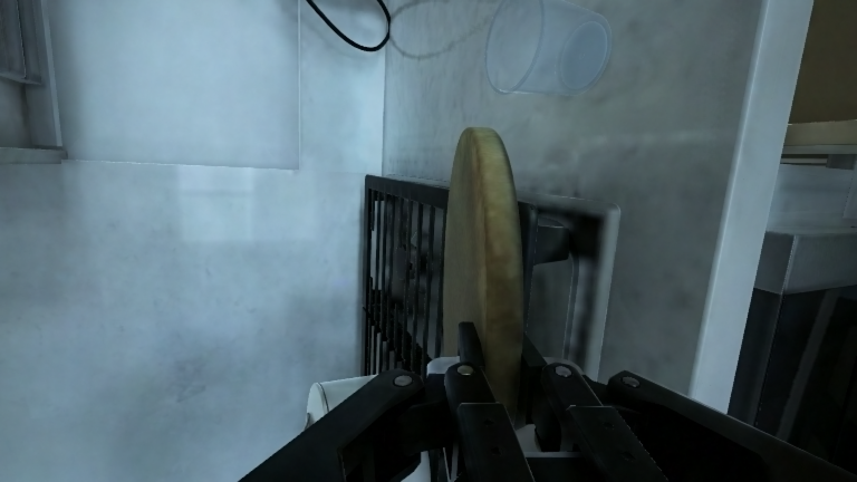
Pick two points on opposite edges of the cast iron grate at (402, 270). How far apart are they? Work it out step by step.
True span ≈ 24.2 cm
Opposite edges: (398, 349), (407, 181)
Span in pixels = √((407 - 398)² + (349 - 181)²) = 168 px
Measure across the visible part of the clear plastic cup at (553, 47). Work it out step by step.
True span ≈ 8.8 cm
Opposite edges: (485, 46), (611, 48)
Span in pixels = √((611 - 485)² + (48 - 46)²) = 126 px
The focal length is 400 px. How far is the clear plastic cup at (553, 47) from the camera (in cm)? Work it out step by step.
Distance from the camera = focal length × true span / span in pixels = 400 × 8.8 / 126 = 27.9 cm
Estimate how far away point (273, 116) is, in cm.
70.9
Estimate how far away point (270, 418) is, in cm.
78.5
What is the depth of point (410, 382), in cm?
11.3
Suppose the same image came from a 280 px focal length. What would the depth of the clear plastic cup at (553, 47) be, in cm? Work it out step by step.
Distance from the camera = focal length × true span / span in pixels = 280 × 8.8 / 126 = 19.6 cm
